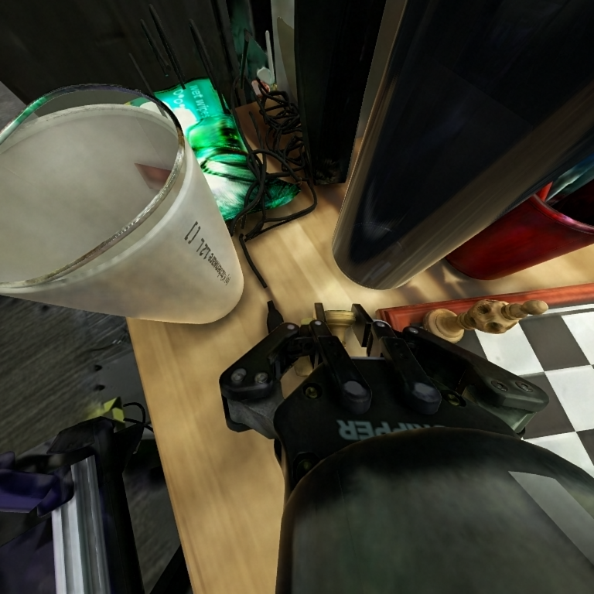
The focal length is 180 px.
> Give me the range from the camera to the surface at (x=260, y=297).
A: 9.0 cm
B: 18.2 cm
C: 36.8 cm
B: 18.2 cm
> Let me know the depth of the white cup at (x=134, y=249).
A: 6.2 cm
B: 3.5 cm
C: 10.8 cm
A: 6.2 cm
> Please tell me the depth of the surface at (x=351, y=137) as seen from the camera.
A: 8.7 cm
B: 17.7 cm
B: 17.7 cm
> Which is more close to camera, the surface at (x=480, y=283) or the surface at (x=425, y=318)?
A: the surface at (x=425, y=318)
B: the surface at (x=480, y=283)
A: the surface at (x=425, y=318)
> I'm trying to figure out if the surface at (x=142, y=343) or the surface at (x=60, y=139) is closer to the camera. Which?
A: the surface at (x=60, y=139)
B: the surface at (x=142, y=343)
A: the surface at (x=60, y=139)
> What is the distance between the camera and the surface at (x=194, y=407)?
A: 24.4 cm
B: 15.1 cm
C: 5.8 cm
D: 9.3 cm
B: 15.1 cm
> What is the true 3D distance from the surface at (x=480, y=283) to the white cup at (x=134, y=249)?
A: 27.5 cm
B: 16.6 cm
C: 10.0 cm
D: 6.1 cm
A: 27.5 cm
